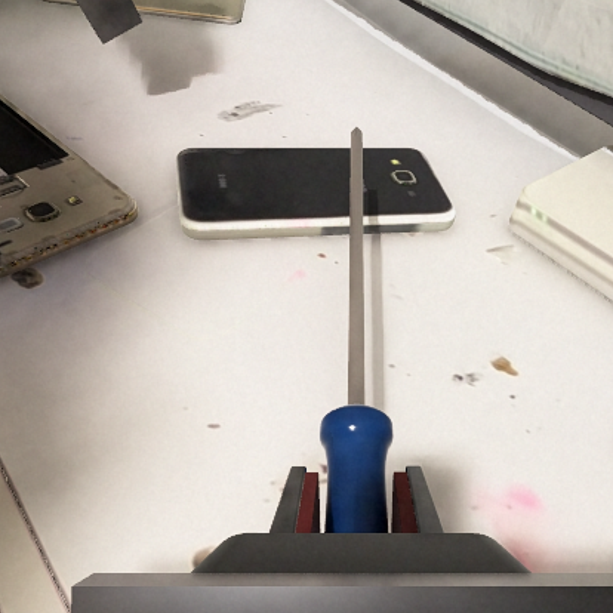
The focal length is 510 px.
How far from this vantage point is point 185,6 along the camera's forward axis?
0.468m

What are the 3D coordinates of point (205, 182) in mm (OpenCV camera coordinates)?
(-49, -58, 284)

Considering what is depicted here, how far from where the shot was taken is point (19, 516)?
0.528 feet

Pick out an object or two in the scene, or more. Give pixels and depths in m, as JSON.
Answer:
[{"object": "blue handled screwdriver", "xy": [360, 473], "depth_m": 0.116}, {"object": "black phone", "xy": [216, 203], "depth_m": 0.272}]

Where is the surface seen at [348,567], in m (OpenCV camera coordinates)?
(0.003, 0.016, 0.029)

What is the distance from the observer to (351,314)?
159 mm

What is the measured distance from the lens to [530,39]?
324 millimetres

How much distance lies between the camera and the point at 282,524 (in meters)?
0.092

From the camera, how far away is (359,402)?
0.446ft

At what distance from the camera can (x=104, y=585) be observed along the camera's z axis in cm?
2.3

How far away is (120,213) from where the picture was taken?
0.870ft
